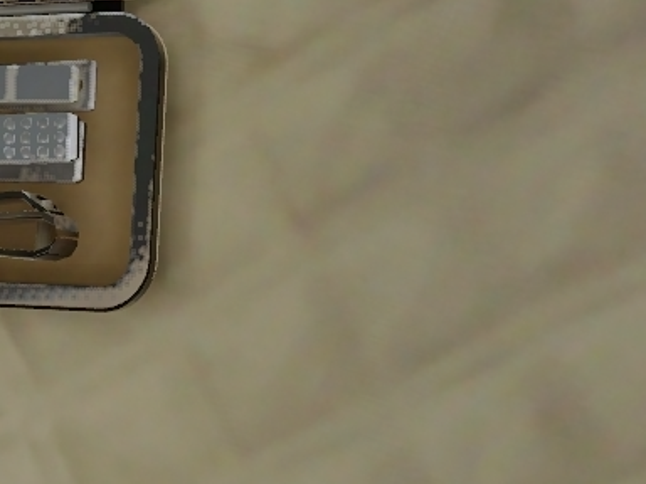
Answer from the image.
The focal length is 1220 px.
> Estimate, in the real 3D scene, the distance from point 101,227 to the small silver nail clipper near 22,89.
3.3 cm
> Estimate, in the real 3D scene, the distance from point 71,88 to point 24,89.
1.0 cm
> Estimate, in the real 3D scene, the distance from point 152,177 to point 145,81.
1.9 cm
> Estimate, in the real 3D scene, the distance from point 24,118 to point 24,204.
1.8 cm
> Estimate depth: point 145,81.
23.9 cm
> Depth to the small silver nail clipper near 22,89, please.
24.7 cm
